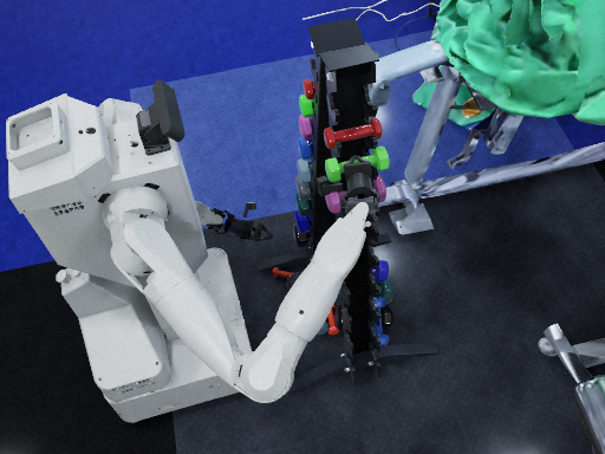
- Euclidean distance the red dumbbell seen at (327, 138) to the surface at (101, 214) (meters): 0.6
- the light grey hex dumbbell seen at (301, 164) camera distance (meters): 2.1
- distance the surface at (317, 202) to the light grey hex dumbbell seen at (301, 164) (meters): 0.2
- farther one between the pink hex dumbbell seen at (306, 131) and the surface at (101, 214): pink hex dumbbell seen at (306, 131)
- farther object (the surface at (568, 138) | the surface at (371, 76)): surface at (568, 138)
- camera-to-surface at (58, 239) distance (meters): 1.7
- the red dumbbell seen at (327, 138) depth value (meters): 1.6
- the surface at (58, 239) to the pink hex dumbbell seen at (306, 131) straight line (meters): 0.7
